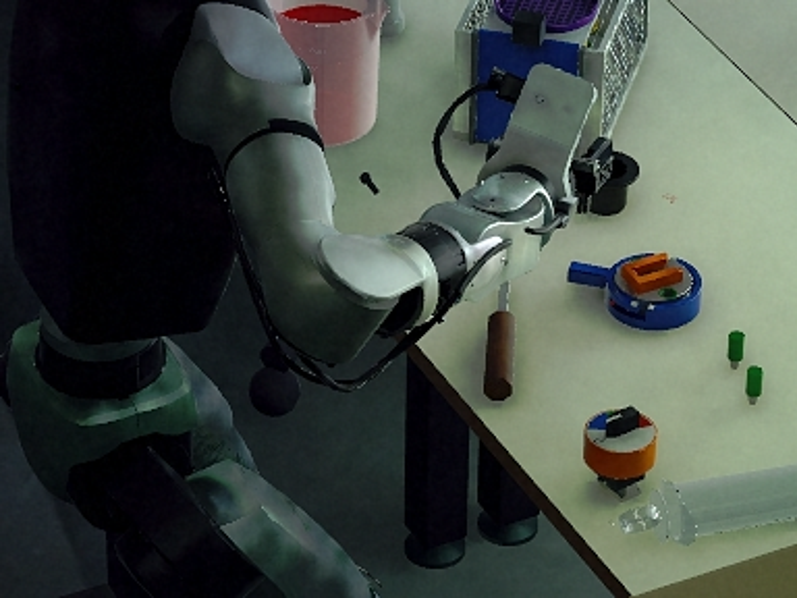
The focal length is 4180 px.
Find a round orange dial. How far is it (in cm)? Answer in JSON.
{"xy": [613, 451], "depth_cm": 283.0}
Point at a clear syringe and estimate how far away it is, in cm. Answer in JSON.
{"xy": [715, 509], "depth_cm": 281.2}
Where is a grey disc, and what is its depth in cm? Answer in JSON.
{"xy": [648, 275], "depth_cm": 302.9}
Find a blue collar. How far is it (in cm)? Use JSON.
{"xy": [596, 277], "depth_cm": 305.0}
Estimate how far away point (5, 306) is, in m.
4.367
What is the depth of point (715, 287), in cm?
307.5
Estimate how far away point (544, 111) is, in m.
2.841
